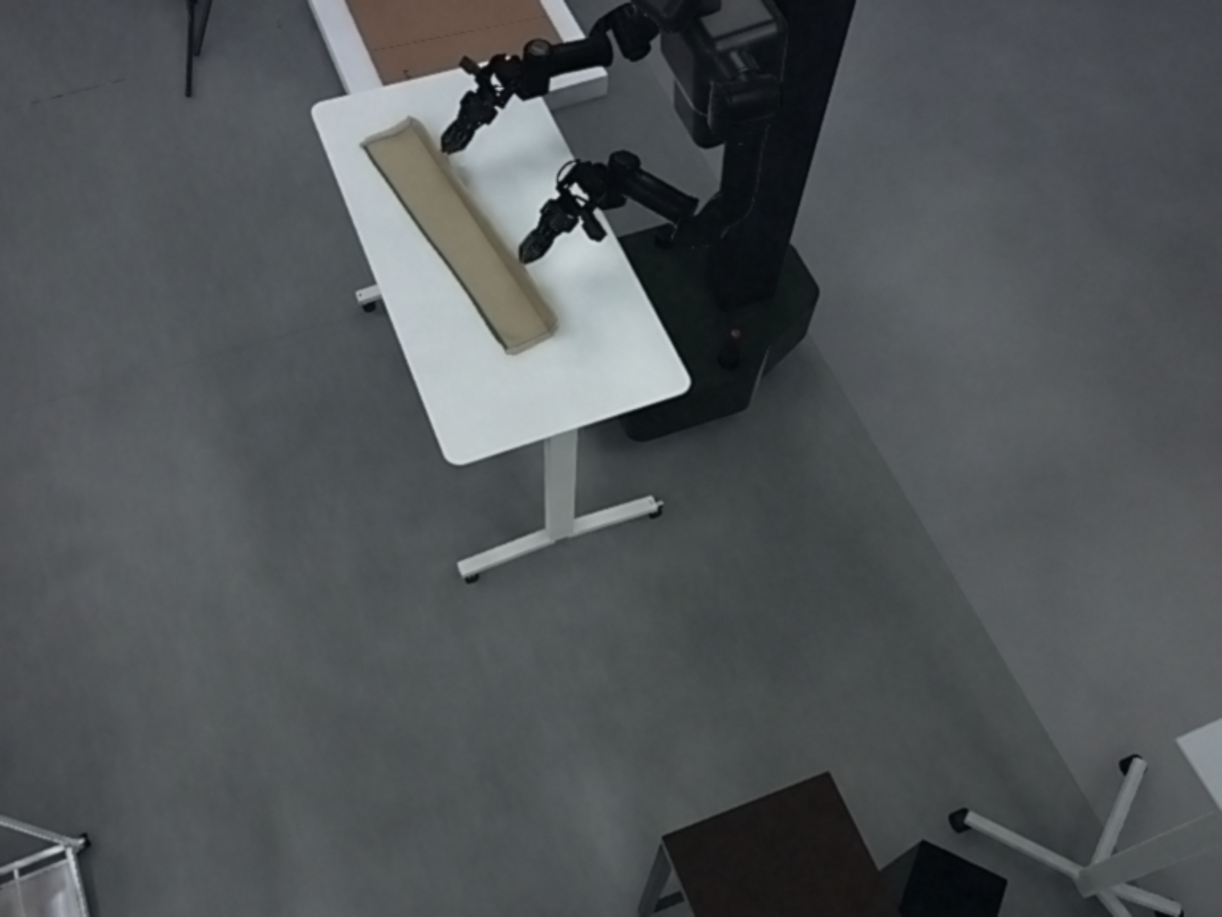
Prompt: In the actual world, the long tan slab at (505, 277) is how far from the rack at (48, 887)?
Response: 183 centimetres

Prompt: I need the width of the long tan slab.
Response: 16 centimetres

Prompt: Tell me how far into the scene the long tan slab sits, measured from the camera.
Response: 279 centimetres

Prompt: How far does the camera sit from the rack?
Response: 273 centimetres

